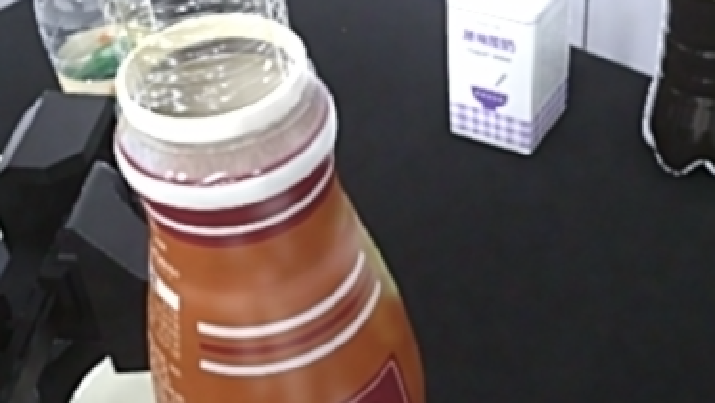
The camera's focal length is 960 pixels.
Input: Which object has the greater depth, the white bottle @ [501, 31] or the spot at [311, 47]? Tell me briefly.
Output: The spot at [311, 47], it's more distant.
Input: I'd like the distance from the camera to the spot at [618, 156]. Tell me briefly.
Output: Depth: 57 centimeters.
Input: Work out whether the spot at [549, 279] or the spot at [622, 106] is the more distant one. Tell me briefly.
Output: The spot at [622, 106], it's more distant.
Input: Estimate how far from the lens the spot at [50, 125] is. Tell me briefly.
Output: It's 27 centimeters away.
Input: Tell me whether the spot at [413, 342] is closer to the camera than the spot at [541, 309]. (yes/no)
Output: Yes
